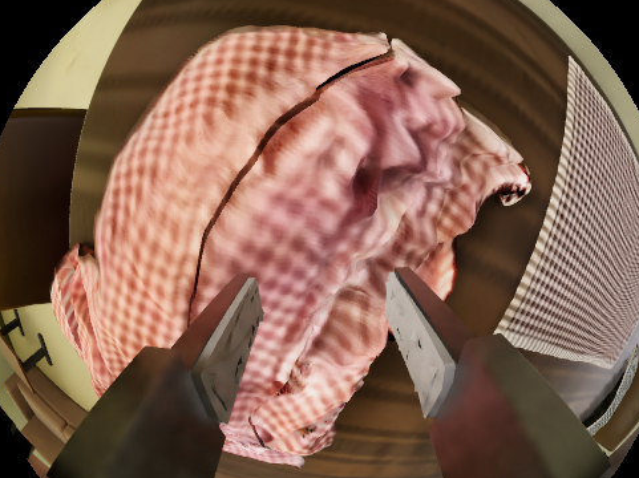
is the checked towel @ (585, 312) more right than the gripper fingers yes
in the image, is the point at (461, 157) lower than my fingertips no
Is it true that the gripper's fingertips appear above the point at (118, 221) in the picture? no
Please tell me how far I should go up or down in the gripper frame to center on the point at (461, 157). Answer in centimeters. 4.9 cm up
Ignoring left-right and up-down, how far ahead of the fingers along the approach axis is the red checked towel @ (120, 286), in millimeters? 22 mm
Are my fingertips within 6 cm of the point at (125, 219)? no
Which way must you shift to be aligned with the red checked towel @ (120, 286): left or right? left
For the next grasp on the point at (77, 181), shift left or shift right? left
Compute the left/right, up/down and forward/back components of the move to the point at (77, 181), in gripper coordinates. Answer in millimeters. 209 mm to the left, 59 mm up and 78 mm forward
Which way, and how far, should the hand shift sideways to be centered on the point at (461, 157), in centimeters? 7.2 cm to the right
